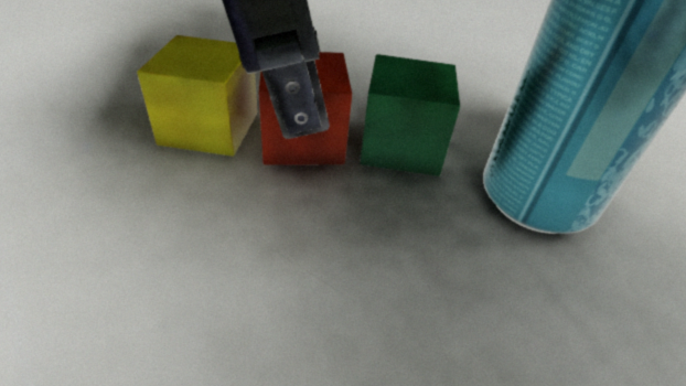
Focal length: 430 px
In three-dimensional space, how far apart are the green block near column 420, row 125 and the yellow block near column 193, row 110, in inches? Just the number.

5.0

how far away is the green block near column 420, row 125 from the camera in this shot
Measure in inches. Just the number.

9.3

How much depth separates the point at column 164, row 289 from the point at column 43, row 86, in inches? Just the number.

4.3

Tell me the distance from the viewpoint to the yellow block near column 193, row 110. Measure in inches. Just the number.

9.4

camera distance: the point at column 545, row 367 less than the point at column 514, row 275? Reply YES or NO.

YES

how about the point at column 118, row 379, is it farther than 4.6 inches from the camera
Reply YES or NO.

YES

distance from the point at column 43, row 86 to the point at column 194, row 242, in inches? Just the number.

7.5

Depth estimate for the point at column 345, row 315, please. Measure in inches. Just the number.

7.3

